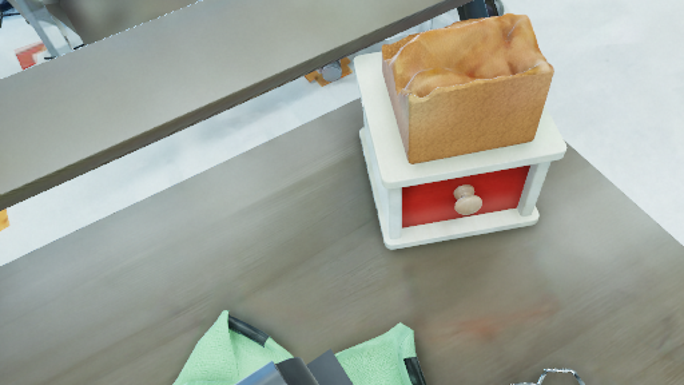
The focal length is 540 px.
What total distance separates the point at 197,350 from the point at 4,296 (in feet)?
0.696

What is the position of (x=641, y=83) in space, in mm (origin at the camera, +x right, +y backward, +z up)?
(878, -1568, 319)

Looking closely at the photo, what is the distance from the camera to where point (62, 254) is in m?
0.533

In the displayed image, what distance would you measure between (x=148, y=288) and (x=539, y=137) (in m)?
0.371

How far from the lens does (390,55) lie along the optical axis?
461 millimetres

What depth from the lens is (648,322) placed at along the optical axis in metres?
0.443

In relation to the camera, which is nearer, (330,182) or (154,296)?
(154,296)

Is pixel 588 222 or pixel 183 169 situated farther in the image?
pixel 183 169

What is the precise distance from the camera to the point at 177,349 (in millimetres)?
465

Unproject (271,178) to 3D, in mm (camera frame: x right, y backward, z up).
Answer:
(-74, -566, 15)

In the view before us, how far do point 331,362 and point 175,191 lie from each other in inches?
13.60

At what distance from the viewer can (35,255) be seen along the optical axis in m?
0.535

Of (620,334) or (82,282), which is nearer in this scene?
(620,334)

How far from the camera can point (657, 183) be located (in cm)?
136.3

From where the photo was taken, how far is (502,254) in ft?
1.610

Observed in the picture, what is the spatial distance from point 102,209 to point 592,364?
4.371 feet

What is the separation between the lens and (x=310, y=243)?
0.515 meters
